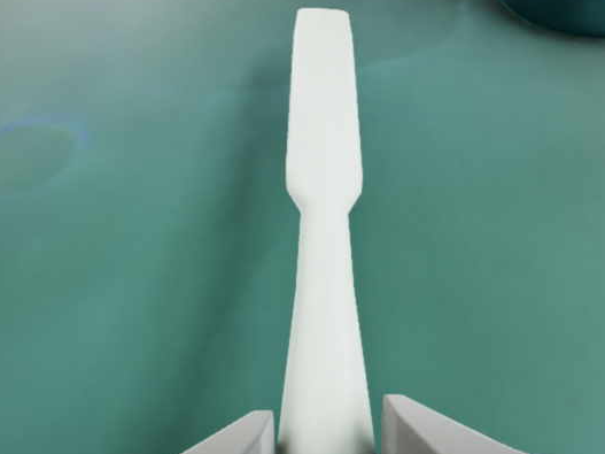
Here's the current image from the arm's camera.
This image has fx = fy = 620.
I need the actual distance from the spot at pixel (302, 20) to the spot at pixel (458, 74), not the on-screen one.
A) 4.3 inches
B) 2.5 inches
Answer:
B
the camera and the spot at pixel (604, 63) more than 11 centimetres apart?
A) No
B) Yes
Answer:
B
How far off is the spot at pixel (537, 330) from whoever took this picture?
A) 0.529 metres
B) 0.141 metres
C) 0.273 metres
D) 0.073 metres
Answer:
B
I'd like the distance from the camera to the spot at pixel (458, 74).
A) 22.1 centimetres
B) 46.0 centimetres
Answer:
A
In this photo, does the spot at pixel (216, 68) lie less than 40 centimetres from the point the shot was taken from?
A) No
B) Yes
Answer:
B
